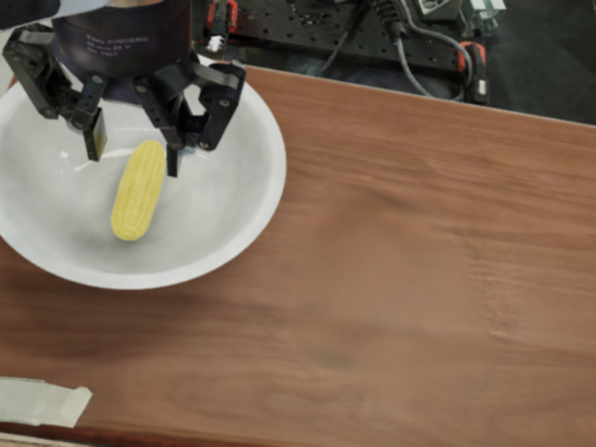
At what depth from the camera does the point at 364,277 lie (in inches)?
20.93

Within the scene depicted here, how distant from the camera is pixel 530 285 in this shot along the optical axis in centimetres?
55.1

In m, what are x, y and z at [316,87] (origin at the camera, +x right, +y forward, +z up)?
(0.017, 0.624, 0.126)

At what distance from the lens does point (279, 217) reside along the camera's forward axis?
54.7 centimetres

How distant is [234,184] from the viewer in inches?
21.01

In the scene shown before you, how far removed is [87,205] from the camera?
0.522 meters

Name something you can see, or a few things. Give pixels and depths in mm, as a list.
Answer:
- yellow toy corn (141, 193): 501 mm
- grey cable (428, 33): 704 mm

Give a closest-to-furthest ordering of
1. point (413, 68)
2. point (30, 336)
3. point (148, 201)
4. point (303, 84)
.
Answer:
1. point (30, 336)
2. point (148, 201)
3. point (303, 84)
4. point (413, 68)

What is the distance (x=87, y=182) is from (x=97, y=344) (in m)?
0.132

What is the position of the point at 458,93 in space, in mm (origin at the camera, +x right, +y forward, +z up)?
(170, 710, 138)

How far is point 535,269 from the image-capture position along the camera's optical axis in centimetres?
56.0

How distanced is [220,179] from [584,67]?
46.7 centimetres

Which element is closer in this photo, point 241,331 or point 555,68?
point 241,331

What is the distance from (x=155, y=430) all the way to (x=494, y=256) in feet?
0.992

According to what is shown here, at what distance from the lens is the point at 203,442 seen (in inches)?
17.83

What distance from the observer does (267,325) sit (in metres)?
0.499

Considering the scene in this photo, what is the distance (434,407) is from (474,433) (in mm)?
33

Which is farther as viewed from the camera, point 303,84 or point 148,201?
point 303,84
